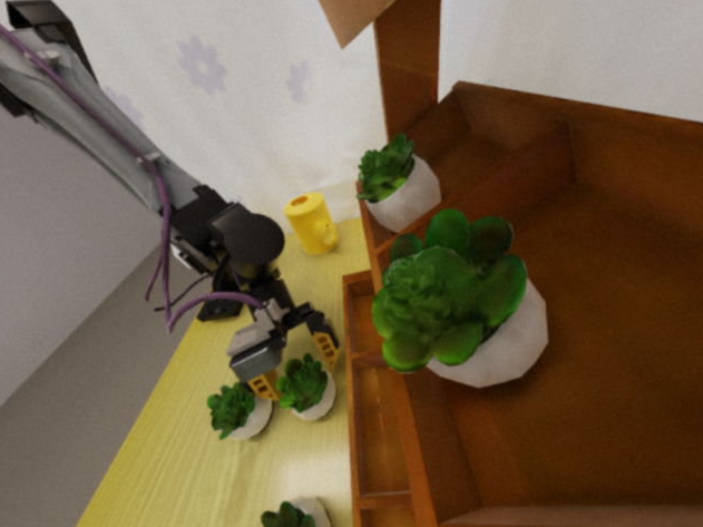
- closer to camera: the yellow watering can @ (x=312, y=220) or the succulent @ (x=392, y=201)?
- The succulent.
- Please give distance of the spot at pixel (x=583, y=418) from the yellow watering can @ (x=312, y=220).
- 43.0cm.
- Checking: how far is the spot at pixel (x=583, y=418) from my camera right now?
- 7.8cm.
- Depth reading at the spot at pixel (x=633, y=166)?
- 8.4cm.
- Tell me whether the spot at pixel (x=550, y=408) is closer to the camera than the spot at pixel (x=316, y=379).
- Yes.
